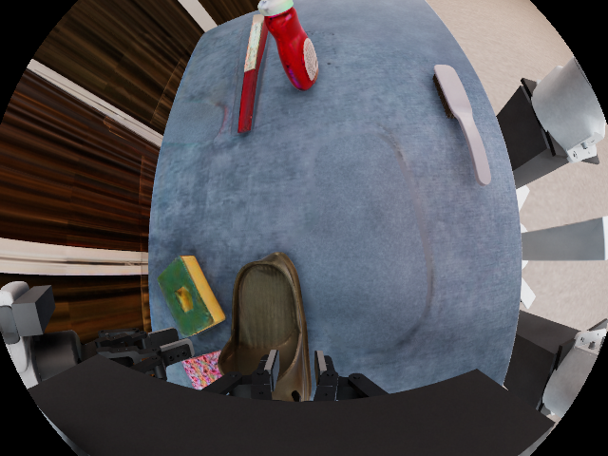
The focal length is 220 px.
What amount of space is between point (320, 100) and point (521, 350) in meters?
0.636

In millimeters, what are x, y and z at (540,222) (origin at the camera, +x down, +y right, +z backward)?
(-28, 1277, -703)

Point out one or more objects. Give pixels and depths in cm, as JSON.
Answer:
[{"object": "red folding fan", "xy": [257, 47], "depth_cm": 33.8}, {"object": "pale pink brush", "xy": [445, 76], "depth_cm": 22.8}, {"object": "red ketchup bottle", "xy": [283, 25], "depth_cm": 18.8}]

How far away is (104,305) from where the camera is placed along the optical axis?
32.0 centimetres

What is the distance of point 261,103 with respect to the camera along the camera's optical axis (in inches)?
13.20

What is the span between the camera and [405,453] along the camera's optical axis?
1.6 centimetres

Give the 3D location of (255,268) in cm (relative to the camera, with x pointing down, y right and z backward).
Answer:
(5.1, -6.2, -27.3)

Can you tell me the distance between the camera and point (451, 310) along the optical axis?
8.94 inches

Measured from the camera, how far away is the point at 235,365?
26.5cm

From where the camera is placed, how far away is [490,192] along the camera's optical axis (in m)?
0.227

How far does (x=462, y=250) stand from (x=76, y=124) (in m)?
0.969

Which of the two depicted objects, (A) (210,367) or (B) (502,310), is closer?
(B) (502,310)

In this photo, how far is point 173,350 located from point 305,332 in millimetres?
164

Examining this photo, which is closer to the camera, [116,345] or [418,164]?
[116,345]

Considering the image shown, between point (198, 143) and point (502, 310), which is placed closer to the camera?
point (502, 310)

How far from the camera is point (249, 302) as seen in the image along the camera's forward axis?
27.2cm

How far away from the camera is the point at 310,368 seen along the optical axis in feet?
0.859

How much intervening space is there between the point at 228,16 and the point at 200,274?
37.50 inches
